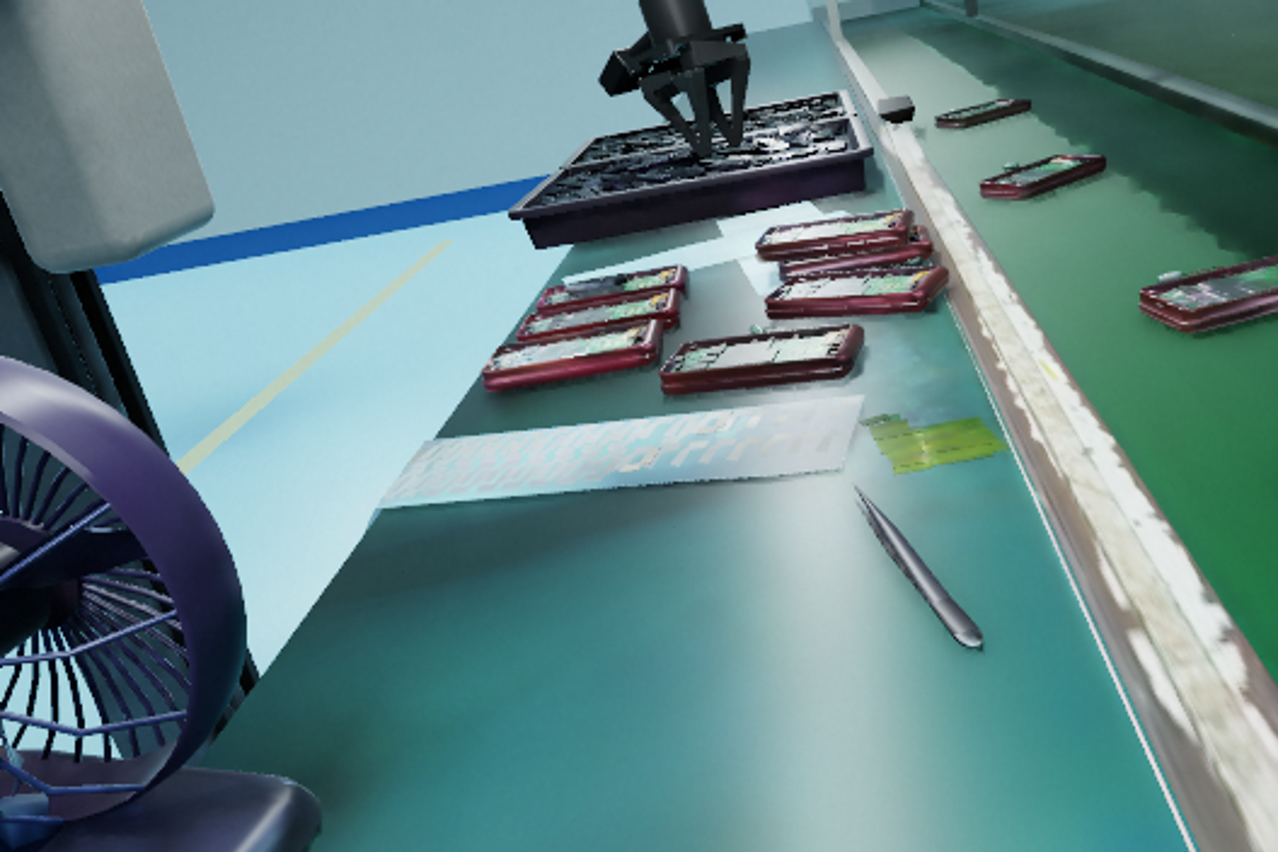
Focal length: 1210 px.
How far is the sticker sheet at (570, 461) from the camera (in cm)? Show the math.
True span ≈ 23.7 cm
Edge pixels: (392, 485), (854, 425)
Span in the image = sqrt((854 - 392)^2 + (485 - 425)^2) = 466 px
Depth = focal length * true span / span in the image = 1210 * 23.7 / 466 = 61.5 cm
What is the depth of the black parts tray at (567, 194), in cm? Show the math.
True span ≈ 34.2 cm
Edge pixels: (508, 217), (873, 148)
Span in the image = sqrt((873 - 508)^2 + (217 - 148)^2) = 371 px
Depth = focal length * true span / span in the image = 1210 * 34.2 / 371 = 111.5 cm
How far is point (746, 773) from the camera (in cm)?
34.7
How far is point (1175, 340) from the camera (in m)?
0.652
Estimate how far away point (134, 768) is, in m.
0.348
